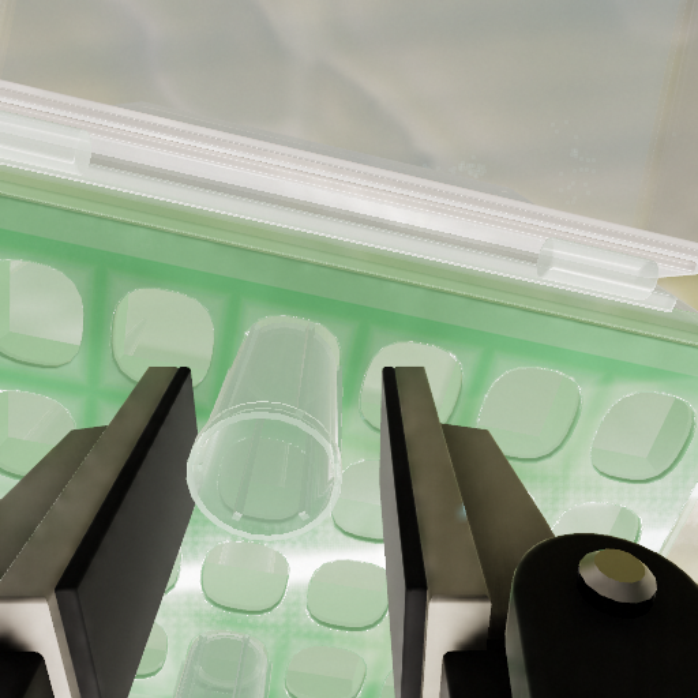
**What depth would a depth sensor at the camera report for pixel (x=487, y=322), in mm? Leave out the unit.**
81

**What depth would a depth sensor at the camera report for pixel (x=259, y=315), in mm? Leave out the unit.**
81

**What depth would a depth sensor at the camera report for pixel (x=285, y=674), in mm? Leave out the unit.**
107

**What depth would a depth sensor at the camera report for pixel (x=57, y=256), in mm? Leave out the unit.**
78

